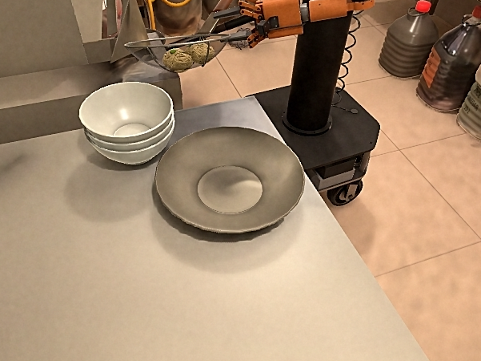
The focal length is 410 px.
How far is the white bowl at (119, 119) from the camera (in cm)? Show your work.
True size ≈ 16.8 cm
Edge pixels: (79, 112), (171, 112)
Size in pixels = 171 - 79 = 92 px
Depth = focal length · true size / size in pixels = 410 · 16.8 / 92 = 74.9 cm
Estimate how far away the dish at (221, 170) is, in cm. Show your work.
True size ≈ 26.9 cm
Edge pixels: (154, 180), (304, 180)
Size in pixels = 304 - 154 = 150 px
Depth = focal length · true size / size in pixels = 410 · 26.9 / 150 = 73.5 cm
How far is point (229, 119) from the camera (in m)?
0.914
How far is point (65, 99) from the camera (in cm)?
93.7
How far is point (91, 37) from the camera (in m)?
1.137
